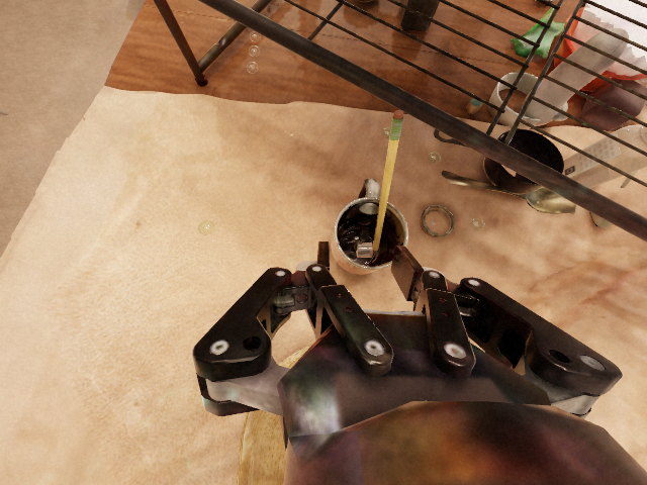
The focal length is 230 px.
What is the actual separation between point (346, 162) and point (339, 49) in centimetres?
22.0

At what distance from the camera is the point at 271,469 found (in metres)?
0.240

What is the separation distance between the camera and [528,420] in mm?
37

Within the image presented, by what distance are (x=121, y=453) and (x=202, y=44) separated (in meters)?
0.577

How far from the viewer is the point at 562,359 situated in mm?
80

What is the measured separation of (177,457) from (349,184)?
0.379 metres

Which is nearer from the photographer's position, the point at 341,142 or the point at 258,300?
the point at 258,300

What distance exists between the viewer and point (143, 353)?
0.912 feet

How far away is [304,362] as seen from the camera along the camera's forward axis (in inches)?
2.90

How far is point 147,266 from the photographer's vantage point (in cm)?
30.1

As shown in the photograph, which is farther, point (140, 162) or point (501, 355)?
point (140, 162)

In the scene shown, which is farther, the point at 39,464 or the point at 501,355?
the point at 39,464

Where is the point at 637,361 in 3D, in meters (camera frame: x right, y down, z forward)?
(0.396, 0.150, 0.294)

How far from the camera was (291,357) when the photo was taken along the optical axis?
0.848ft

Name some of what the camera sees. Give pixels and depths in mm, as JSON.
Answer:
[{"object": "yellow pencil", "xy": [388, 168], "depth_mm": 197}, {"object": "metal spoon", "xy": [544, 206], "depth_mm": 337}, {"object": "dark wire rack", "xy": [479, 140], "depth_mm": 196}]

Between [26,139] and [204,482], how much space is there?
1816 mm

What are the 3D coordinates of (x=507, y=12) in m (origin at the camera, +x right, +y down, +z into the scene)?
(0.343, -0.427, 0.433)

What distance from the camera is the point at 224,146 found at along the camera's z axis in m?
0.341
